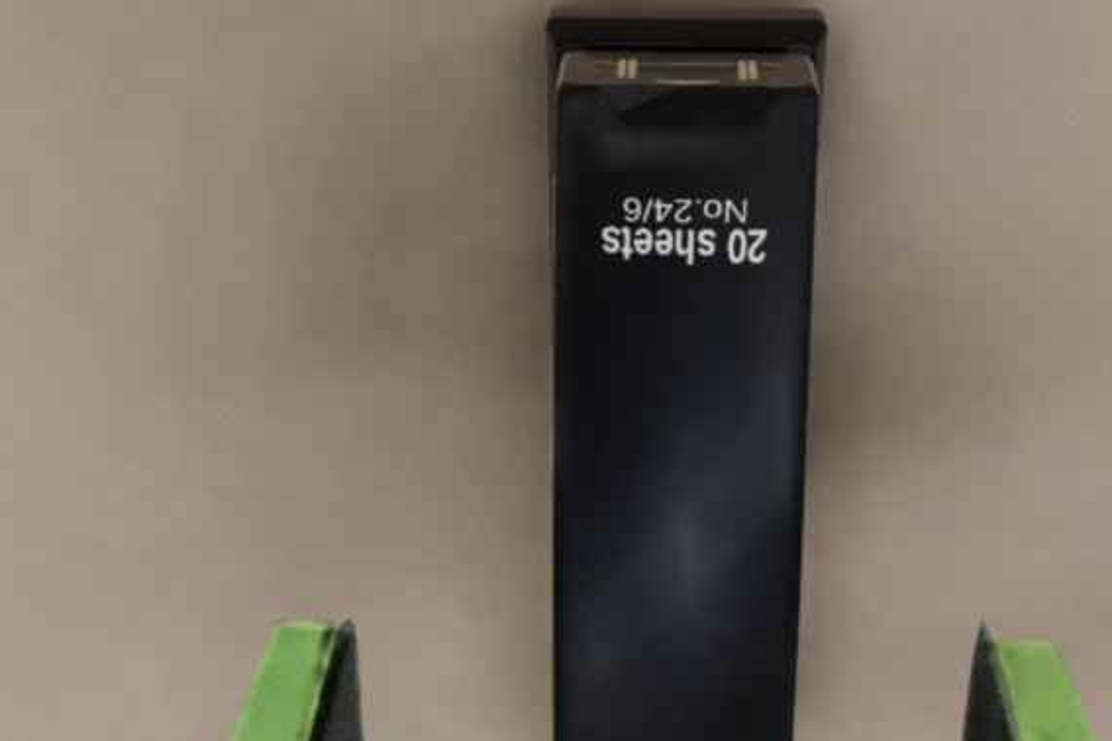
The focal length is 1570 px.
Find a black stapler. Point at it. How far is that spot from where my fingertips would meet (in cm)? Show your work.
Where the fingertips would meet: pixel (661, 665), depth ≈ 16.4 cm
Black stapler: pixel (642, 696), depth ≈ 17.7 cm
Forward = object depth - fingertip depth = 17.7 - 16.4 = 1.3 cm
Right of the fingertips ≈ -0.2 cm
Down from the fingertips ≈ 0.5 cm
Distance = sqrt(forward^2 + right^2 + down^2) = sqrt(1.3^2 + (-0.2)^2 + 0.5^2) = 1.4 cm
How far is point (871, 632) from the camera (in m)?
0.236
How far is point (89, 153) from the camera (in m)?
0.203
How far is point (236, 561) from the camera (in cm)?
23.4
